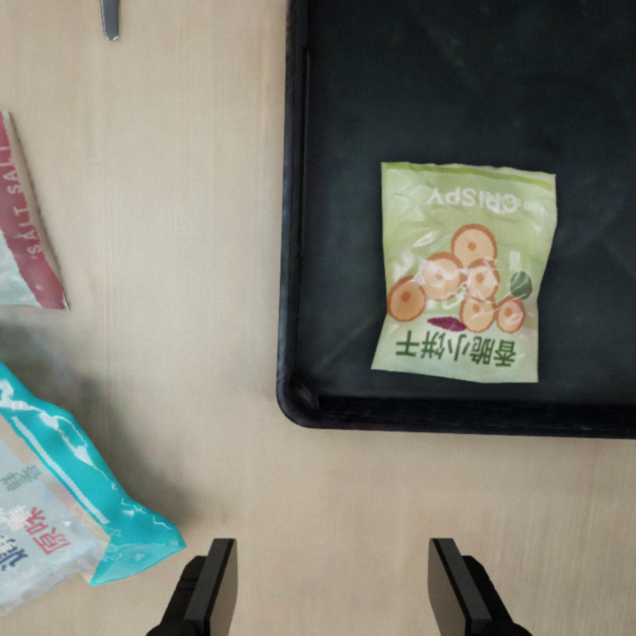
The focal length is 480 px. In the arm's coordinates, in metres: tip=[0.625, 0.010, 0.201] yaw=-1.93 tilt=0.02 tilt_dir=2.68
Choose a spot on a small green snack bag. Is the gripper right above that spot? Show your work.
Small green snack bag: at (475, 281)
Spot straight below the gripper: (326, 417)
Error right in the picture ≈ 0.074 m
Error up in the picture ≈ 0.084 m
Picture right, in the arm's axes = (cos(yaw), sin(yaw)) = (cos(-1.93), sin(-1.93)) = (-0.352, -0.936)
Picture up, in the arm's axes = (-sin(yaw), cos(yaw)) = (0.936, -0.352)
Move = error right · picture right + error up · picture up = 0.074 · (-0.352, -0.936) + 0.084 · (0.936, -0.352) = (0.053, -0.099) m
Target = tip + move = (0.625, 0.010) + (0.053, -0.099) = (0.678, -0.089) m
Distance to move = √(0.053² + (-0.099)²) = 0.112 m
Lined up (within 0.02 m)? 0.112 ≥ 0.02, so no
